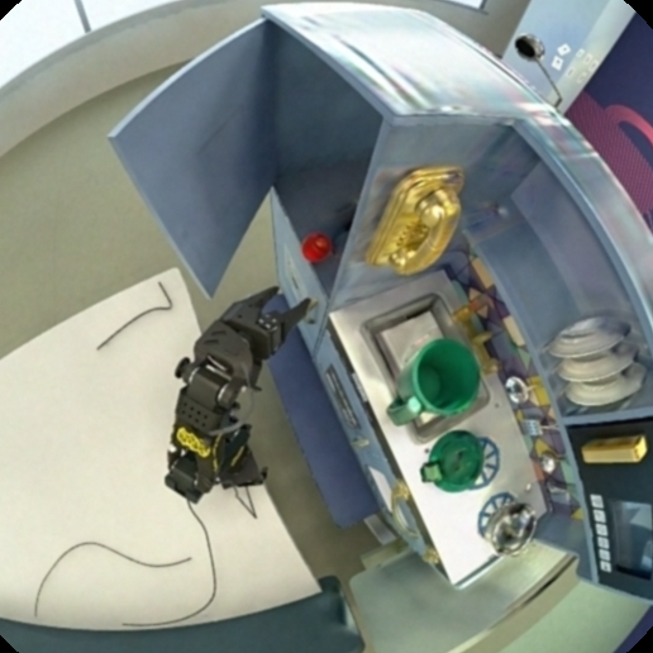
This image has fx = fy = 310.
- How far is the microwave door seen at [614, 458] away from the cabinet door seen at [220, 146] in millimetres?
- 489 millimeters
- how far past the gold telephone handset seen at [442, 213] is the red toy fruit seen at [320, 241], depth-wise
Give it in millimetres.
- 204 millimeters
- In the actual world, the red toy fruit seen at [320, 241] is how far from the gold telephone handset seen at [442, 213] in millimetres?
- 229 millimeters
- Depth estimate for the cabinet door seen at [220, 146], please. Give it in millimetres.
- 280 millimeters
